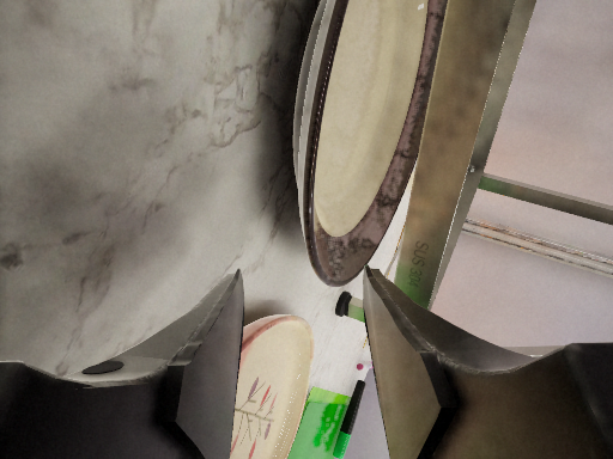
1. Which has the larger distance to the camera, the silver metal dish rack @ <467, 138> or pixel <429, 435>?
The silver metal dish rack @ <467, 138>
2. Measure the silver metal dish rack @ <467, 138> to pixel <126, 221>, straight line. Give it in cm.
19.4 cm
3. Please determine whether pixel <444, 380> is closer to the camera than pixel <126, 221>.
Yes
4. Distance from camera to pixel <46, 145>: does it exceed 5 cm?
Yes
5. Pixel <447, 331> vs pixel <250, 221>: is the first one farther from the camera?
No
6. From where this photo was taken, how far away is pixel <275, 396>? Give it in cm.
29.7 cm
